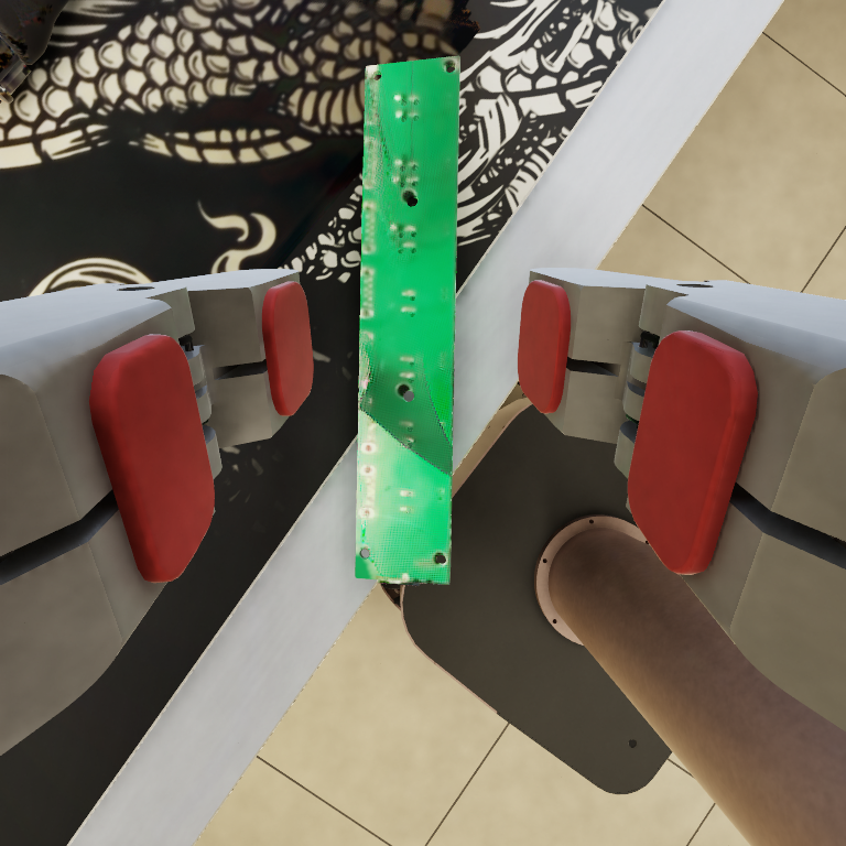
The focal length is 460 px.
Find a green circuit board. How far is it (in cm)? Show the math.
Location: (420, 144)
Opposite edges: (402, 584), (412, 60)
Apparent span = √((412 − 402)² + (584 − 60)²) = 524 px
Actual span ≈ 16.0 cm
Distance = focal length × actual span / apparent span = 460 × 16.0 / 524 = 14.0 cm
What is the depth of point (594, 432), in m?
0.10
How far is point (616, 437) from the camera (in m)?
0.10
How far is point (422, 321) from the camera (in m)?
0.14
